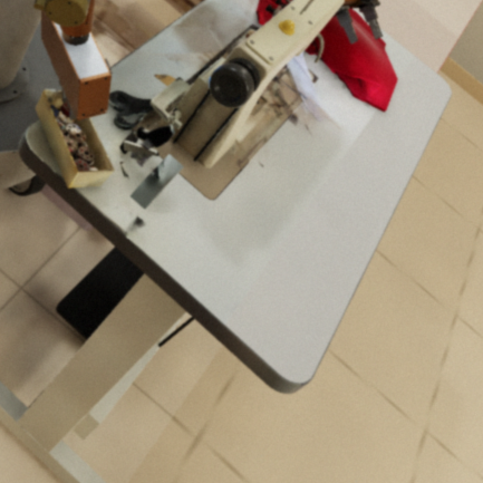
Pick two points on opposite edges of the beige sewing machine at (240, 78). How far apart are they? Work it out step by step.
Actual span ≈ 17.6 cm
Edges: (216, 56), (285, 119)
Span in pixels = √((285 - 216)² + (119 - 56)²) = 93 px
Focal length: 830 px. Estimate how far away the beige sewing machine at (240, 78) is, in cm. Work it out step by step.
Distance from the camera = focal length × actual span / span in pixels = 830 × 17.6 / 93 = 157.1 cm
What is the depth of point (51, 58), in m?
1.164
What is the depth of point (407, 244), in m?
2.800
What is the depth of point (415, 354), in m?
2.461
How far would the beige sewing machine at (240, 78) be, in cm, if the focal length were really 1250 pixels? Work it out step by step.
Distance from the camera = focal length × actual span / span in pixels = 1250 × 17.6 / 93 = 236.6 cm
